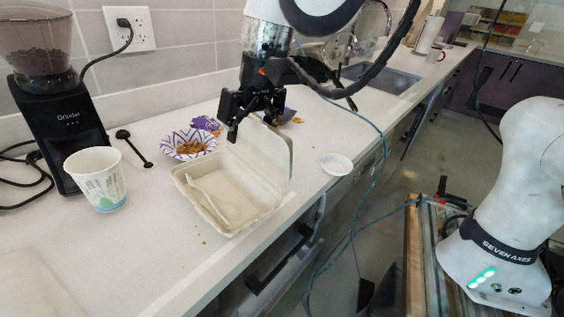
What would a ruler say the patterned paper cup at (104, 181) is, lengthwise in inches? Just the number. 5.1
